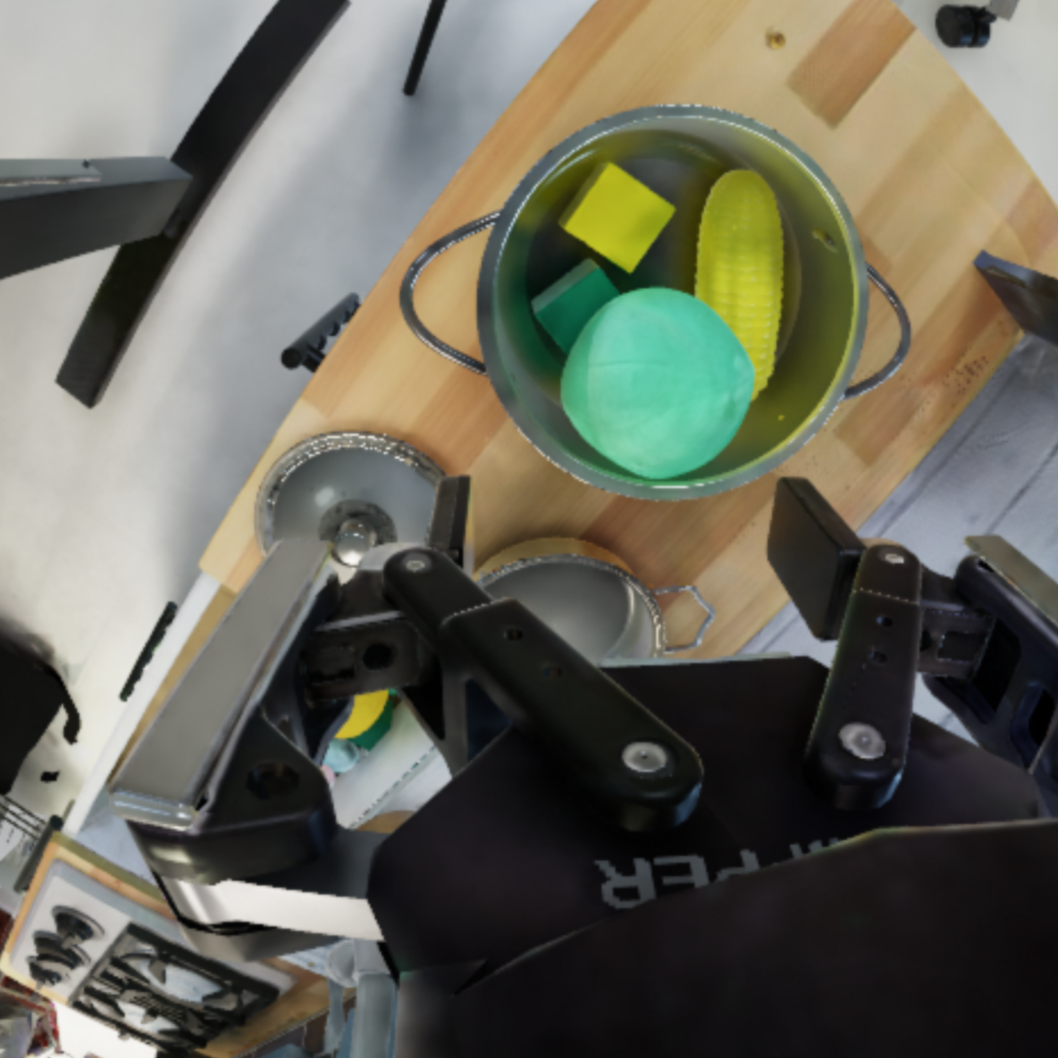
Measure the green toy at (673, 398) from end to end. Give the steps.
Physical span ~ 6.2 cm
Edges: (592, 317), (724, 449)
Span in the image = sqrt((724 - 592)**2 + (449 - 317)**2) = 187 px
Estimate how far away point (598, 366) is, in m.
0.23
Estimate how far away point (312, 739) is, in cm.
10.8
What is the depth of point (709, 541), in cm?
33.4
